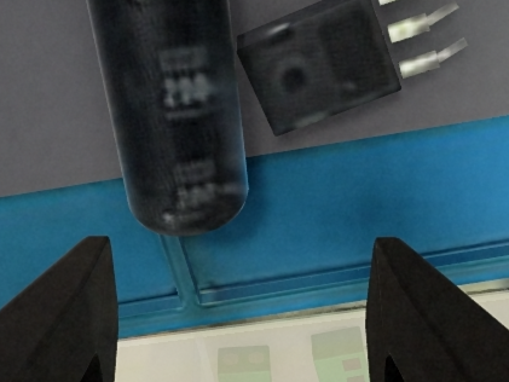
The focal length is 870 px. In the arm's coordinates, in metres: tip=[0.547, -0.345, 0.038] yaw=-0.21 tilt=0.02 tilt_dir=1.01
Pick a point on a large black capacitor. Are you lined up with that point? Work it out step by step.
Large black capacitor: at (154, 85)
Going straight down, the gripper lands at: (240, 161)
Offset right in the image: about -0.012 m
Offset up in the image: about 0.016 m
Image right, in the arm's axes = (cos(yaw), sin(yaw)) = (cos(-0.21), sin(-0.21)) = (0.978, -0.208)
Image up, in the arm's axes = (-sin(yaw), cos(yaw)) = (0.208, 0.978)
Move = offset right * image right + offset up * image up = -0.012 * (0.978, -0.208) + 0.016 * (0.208, 0.978) = (-0.008, 0.018) m
Goal = tip + move = (0.547, -0.345) + (-0.008, 0.018) = (0.539, -0.327) m
Distance to move = sqrt((-0.008)^2 + 0.018^2) = 0.01970 m
Lined up (within 0.02 m)? 0.01970 < 0.02, so yes
